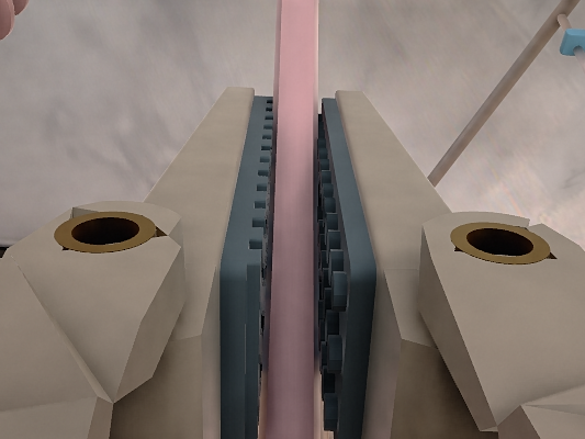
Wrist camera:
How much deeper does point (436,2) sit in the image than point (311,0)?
63.7 centimeters.
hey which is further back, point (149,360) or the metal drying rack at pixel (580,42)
The metal drying rack at pixel (580,42).
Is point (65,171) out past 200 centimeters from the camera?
No.
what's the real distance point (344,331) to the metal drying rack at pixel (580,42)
61.8 centimeters.
